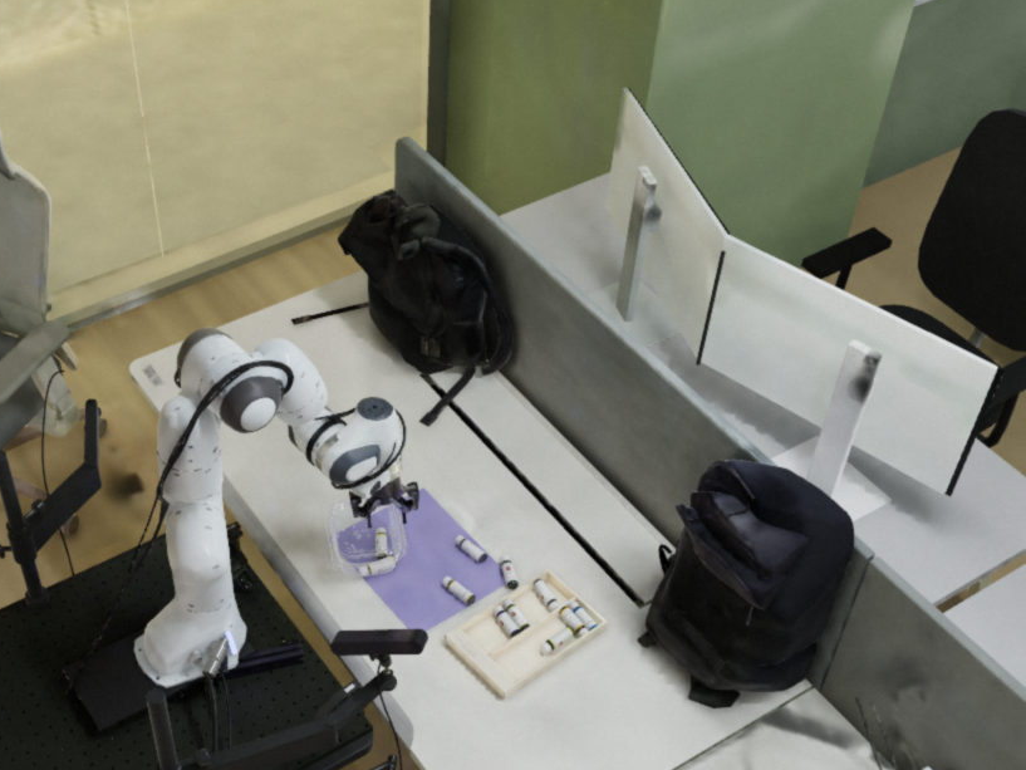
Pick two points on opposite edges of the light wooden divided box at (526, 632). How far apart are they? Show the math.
True size ≈ 18.7 cm
Opposite edges: (502, 597), (551, 668)
Apparent size = √((551 - 502)² + (668 - 597)²) = 86 px
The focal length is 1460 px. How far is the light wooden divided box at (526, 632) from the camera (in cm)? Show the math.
Distance from the camera = focal length × true size / apparent size = 1460 × 18.7 / 86 = 317.5 cm
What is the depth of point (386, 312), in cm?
355.6
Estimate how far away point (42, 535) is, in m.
2.91
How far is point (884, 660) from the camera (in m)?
2.71
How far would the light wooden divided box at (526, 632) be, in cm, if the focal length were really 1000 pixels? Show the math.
Distance from the camera = focal length × true size / apparent size = 1000 × 18.7 / 86 = 217.4 cm
